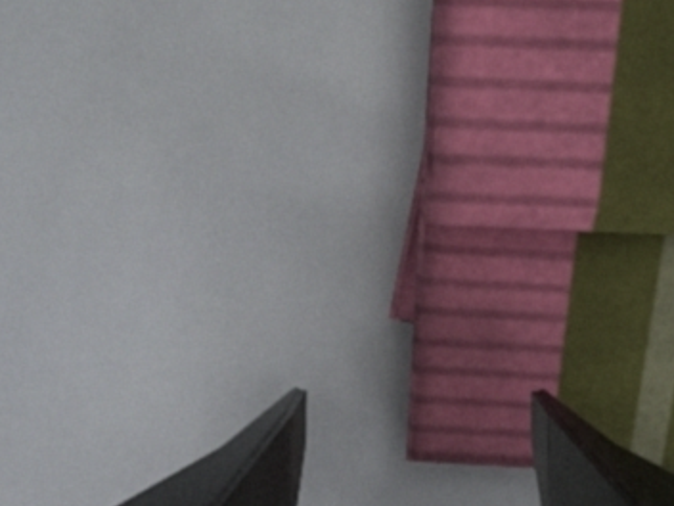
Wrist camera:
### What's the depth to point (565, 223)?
~9.8 centimeters

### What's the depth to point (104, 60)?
~11.9 centimeters

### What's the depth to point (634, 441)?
~11.6 centimeters

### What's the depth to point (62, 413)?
~14.6 centimeters

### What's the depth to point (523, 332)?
~11.3 centimeters

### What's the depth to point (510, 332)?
~11.3 centimeters

